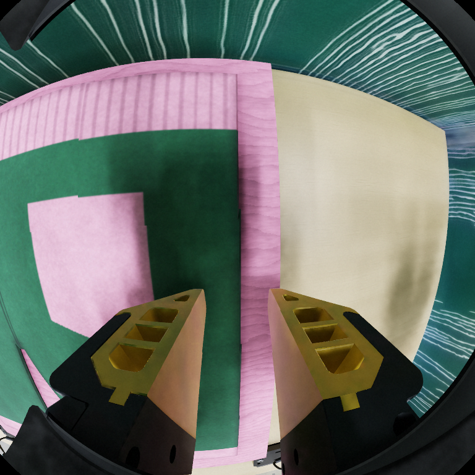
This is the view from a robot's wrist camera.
What direction, left or right, puts the gripper in line with the point at (128, 202)?
=> Going by the photo, left.
What direction, left or right, puts the gripper in line with the point at (420, 242)?
=> Going by the photo, right.
What direction, left or right, puts the gripper in line with the point at (430, 121)?
=> Going by the photo, right.
How far forward is the point at (420, 242), measured from the fingertips along where the gripper points in inches?
=> The point at (420, 242) is 5.1 inches ahead.
How far to go forward till I'm level with the point at (128, 202) in inches?
=> Estimated 0.7 inches.
